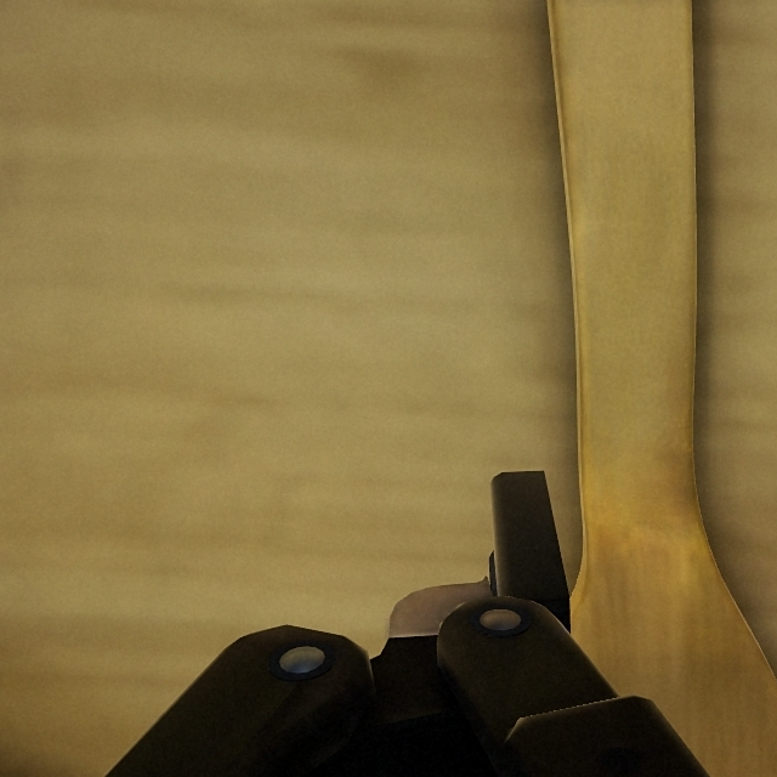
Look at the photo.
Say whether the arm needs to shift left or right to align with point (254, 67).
left
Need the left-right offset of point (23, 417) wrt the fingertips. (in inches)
left: 4.3 in
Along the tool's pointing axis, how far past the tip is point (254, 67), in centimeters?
approx. 6.1 cm
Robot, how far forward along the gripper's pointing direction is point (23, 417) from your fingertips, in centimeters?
approx. 6.0 cm
